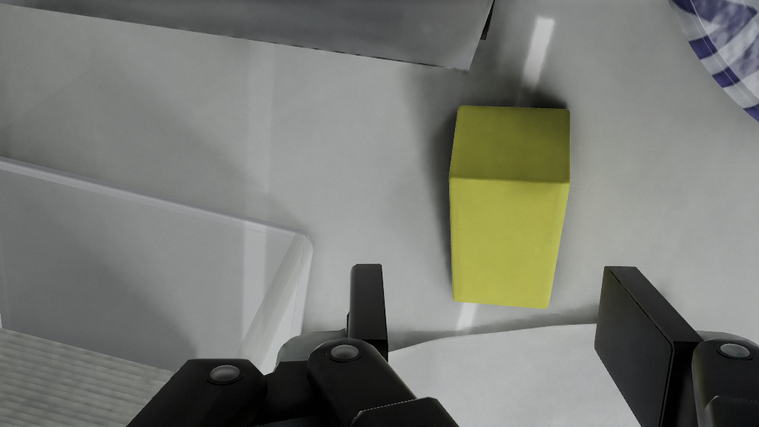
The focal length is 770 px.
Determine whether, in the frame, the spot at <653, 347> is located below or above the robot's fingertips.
Below.
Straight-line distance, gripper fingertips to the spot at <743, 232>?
Around 3.4 inches.
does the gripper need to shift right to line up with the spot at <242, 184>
No.
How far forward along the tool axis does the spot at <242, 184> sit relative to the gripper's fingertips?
Around 2.7 inches.
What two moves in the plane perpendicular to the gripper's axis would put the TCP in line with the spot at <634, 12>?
Right: 1.5 inches; up: 2.4 inches.
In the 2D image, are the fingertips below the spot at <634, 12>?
Yes.
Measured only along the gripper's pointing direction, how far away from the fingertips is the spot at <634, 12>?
Around 1.4 inches.
